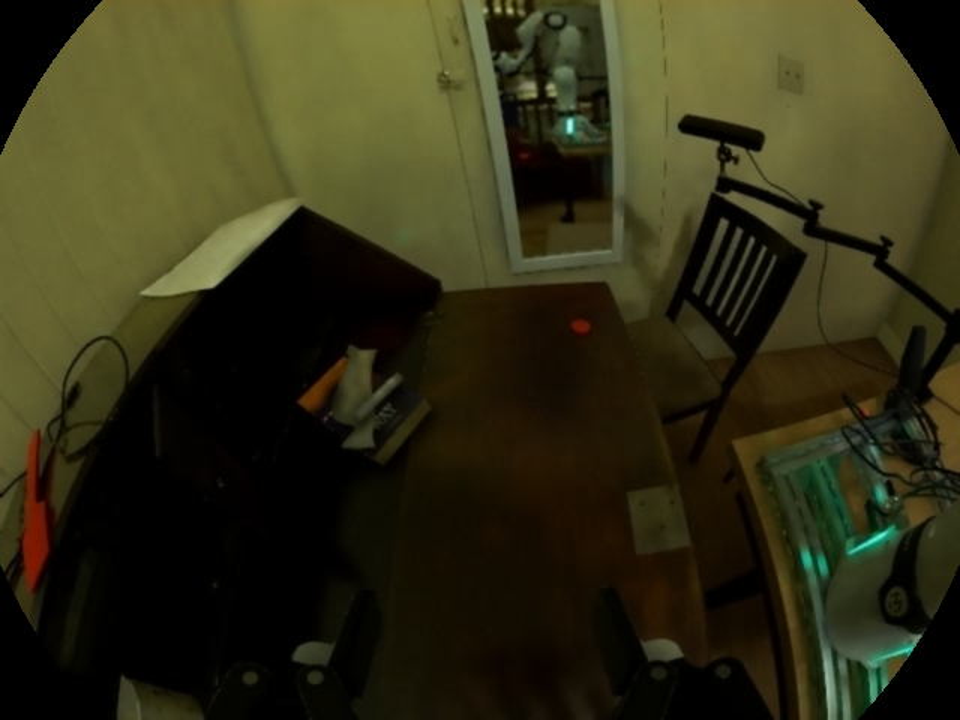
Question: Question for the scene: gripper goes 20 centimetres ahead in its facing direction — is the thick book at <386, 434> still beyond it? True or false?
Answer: True.

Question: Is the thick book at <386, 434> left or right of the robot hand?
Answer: Left.

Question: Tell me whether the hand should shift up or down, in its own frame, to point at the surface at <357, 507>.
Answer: Down.

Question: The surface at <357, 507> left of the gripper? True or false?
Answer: True.

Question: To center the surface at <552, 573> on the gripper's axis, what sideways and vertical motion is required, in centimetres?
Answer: 7.3 centimetres to the right / 16.2 centimetres down.

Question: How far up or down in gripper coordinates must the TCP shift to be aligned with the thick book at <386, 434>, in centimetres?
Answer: 5.9 centimetres down.

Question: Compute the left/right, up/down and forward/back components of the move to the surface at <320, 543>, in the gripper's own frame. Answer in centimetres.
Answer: 19.6 centimetres to the left / 17.4 centimetres down / 22.3 centimetres forward.

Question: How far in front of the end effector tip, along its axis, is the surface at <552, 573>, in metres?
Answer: ~0.176 metres.

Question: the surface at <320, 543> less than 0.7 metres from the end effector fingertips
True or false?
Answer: True.

